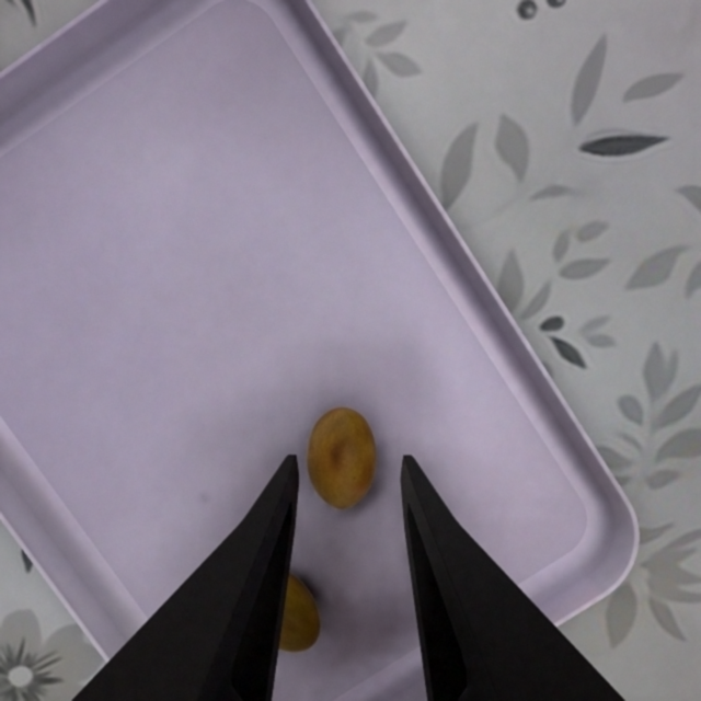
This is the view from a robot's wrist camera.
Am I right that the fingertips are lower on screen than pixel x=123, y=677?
No.

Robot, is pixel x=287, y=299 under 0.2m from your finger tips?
Yes.

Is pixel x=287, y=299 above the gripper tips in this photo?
Yes.

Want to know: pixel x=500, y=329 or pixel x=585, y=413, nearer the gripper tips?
Pixel x=500, y=329.

